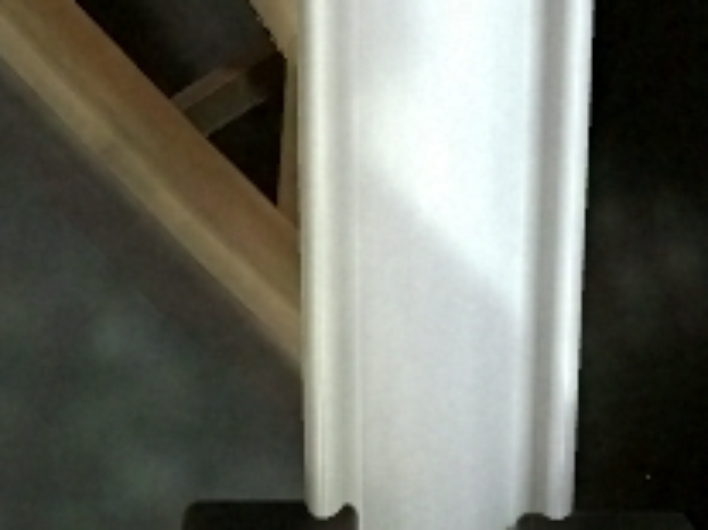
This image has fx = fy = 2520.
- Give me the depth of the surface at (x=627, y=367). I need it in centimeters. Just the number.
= 110.5
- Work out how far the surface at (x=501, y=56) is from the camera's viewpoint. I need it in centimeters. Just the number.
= 9.5
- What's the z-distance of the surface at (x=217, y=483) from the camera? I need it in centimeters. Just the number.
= 47.2
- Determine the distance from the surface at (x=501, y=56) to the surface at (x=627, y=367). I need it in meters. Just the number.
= 1.018
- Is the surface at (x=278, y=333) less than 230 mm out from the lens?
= No
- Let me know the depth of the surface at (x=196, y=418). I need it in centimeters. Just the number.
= 47.0
